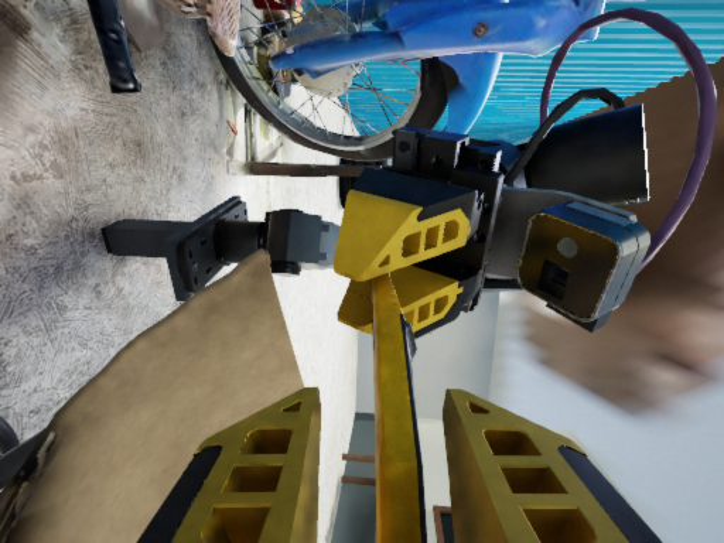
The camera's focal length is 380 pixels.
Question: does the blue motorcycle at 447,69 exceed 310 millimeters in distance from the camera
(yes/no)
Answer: Yes

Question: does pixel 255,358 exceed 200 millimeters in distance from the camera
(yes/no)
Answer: Yes

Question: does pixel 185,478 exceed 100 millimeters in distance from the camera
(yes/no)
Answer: No

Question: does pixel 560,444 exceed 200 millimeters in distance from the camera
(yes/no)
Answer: No

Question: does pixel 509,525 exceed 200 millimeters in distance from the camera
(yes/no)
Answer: No

